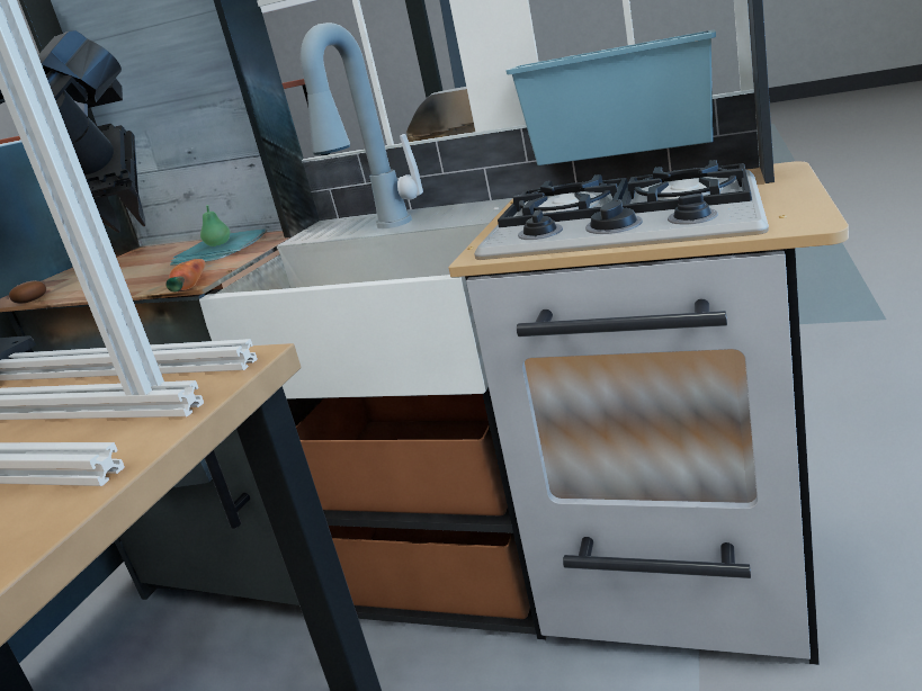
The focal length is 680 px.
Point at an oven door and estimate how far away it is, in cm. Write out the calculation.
Location: (639, 497)
Opposite edges: (506, 473), (798, 454)
Span in the image = sqrt((798 - 506)^2 + (473 - 454)^2) = 293 px
Physical span: about 31.5 cm
Depth = focal length * physical span / span in the image = 680 * 31.5 / 293 = 73.1 cm
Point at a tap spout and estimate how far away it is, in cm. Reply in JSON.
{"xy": [325, 126], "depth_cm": 82.1}
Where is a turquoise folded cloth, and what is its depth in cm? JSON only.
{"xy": [197, 252], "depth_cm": 97.5}
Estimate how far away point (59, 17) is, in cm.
102.9
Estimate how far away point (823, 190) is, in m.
0.720
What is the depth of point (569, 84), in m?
0.841
